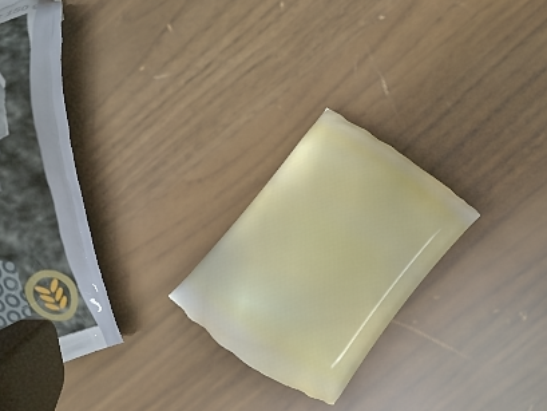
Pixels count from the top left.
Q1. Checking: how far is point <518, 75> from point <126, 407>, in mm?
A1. About 215 mm, straight-line.

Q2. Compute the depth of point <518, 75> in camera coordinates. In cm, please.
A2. Around 26.8 cm.

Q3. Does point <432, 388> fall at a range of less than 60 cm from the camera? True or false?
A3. True.

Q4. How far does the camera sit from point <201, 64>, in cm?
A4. Looks like 30.9 cm.

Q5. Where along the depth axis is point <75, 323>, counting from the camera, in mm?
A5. The camera is 289 mm from point <75, 323>.

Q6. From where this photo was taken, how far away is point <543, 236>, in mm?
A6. Roughly 257 mm from the viewpoint.

